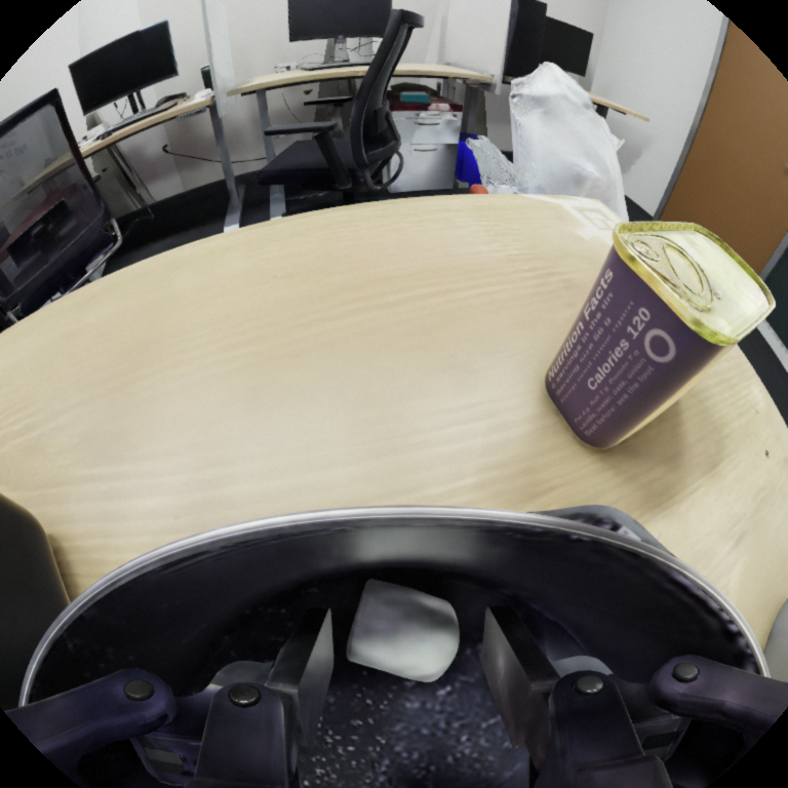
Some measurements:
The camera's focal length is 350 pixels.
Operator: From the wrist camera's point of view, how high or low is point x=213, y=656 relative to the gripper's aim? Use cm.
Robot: 2.3cm down
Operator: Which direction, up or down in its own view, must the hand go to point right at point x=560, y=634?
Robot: Down
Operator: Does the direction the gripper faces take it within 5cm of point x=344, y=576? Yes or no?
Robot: Yes
